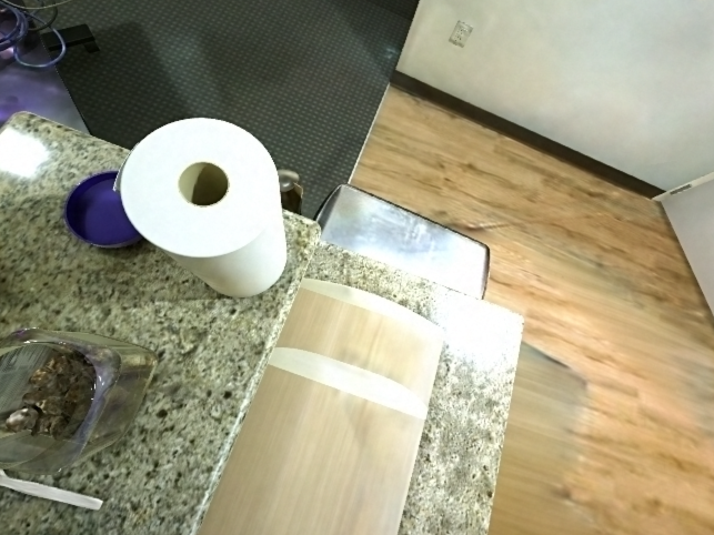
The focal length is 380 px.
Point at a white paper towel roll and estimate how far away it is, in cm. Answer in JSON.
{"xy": [215, 170], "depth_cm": 35.2}
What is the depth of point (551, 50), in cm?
151.1
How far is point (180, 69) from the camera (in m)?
1.705
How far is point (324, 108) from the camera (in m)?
1.818
